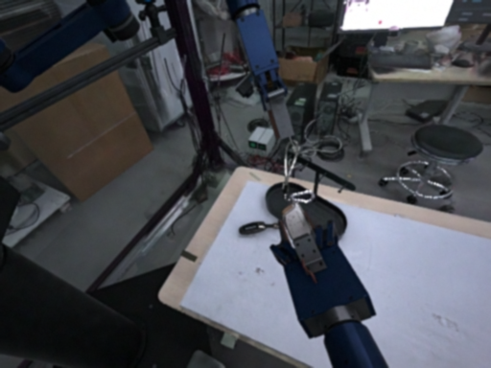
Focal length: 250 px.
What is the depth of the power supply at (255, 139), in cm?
205.8
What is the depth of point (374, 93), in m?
1.867
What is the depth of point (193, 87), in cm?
152.1
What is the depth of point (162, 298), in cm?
72.4
